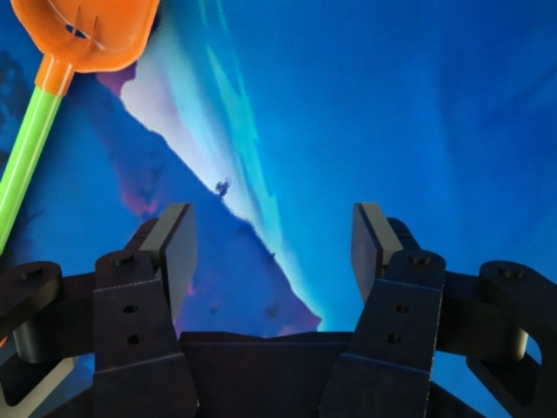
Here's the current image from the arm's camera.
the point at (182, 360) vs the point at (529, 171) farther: The point at (529, 171)
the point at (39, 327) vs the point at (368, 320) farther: The point at (39, 327)
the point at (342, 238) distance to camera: 429 mm
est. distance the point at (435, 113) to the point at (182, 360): 365 mm
